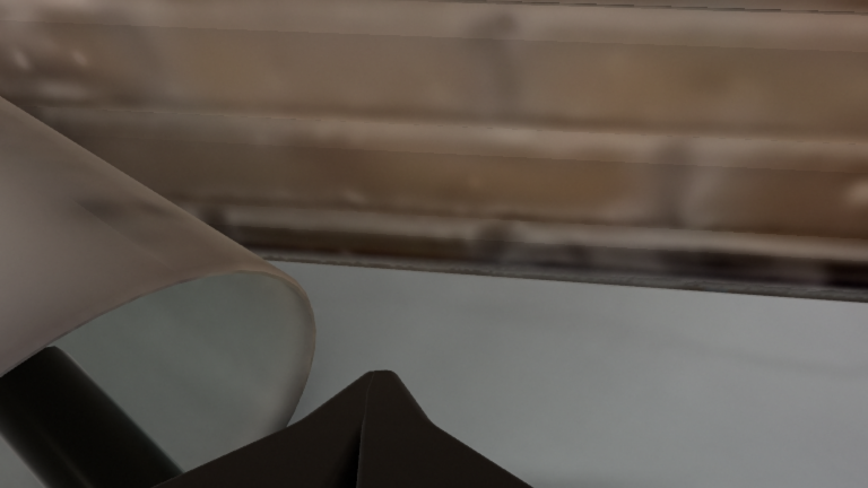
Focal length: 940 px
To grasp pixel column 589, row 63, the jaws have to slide right.
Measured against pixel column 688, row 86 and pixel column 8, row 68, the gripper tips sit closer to pixel column 688, row 86.
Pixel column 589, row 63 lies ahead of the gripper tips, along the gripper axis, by 19 cm.
